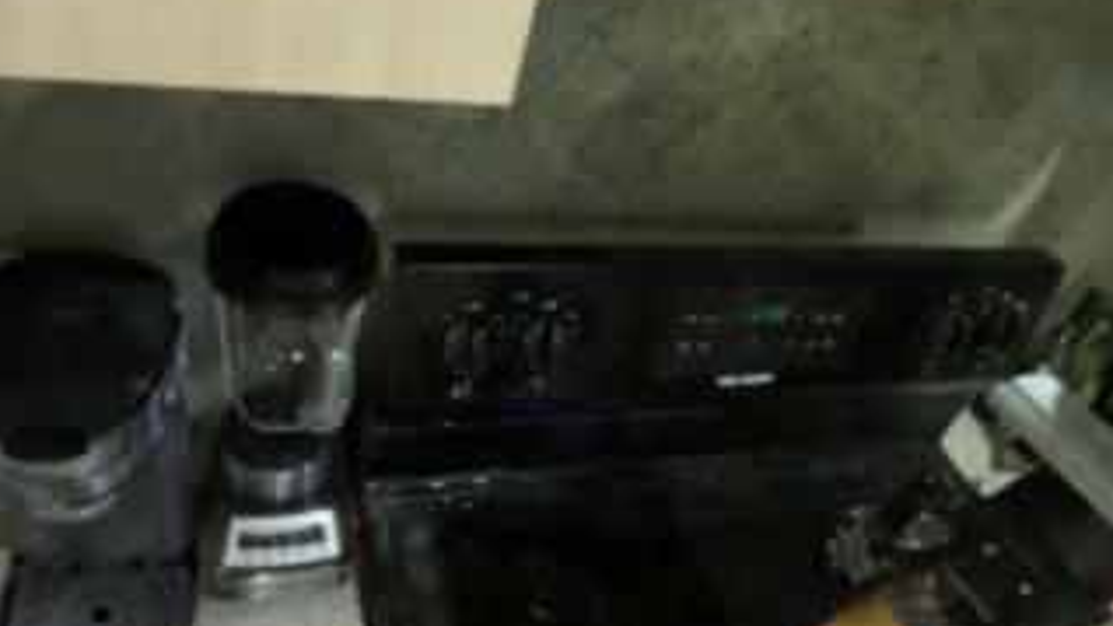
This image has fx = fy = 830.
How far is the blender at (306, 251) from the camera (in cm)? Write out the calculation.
Actual size ≈ 13.8 cm
Edges: (199, 251), (378, 251)
Size in pixels = 378 - 199 = 179 px
Depth = focal length * actual size / size in pixels = 830 * 13.8 / 179 = 64.0 cm
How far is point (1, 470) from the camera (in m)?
0.548
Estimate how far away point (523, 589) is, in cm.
80.1
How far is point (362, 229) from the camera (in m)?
0.658
